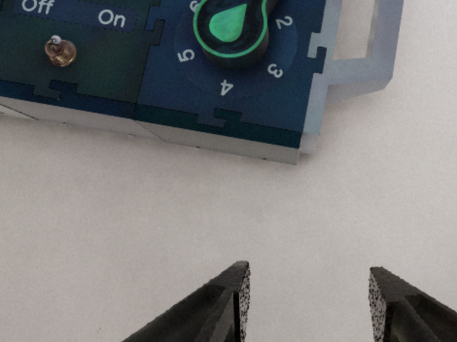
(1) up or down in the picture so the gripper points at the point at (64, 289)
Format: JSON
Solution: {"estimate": "down"}
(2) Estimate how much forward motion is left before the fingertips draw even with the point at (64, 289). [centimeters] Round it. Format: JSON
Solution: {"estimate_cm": 16}
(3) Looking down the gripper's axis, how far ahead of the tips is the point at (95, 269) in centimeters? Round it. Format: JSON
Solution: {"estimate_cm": 16}
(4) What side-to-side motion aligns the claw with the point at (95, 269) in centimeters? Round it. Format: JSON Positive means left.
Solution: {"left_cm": 15}
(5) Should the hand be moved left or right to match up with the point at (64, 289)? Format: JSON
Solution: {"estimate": "left"}
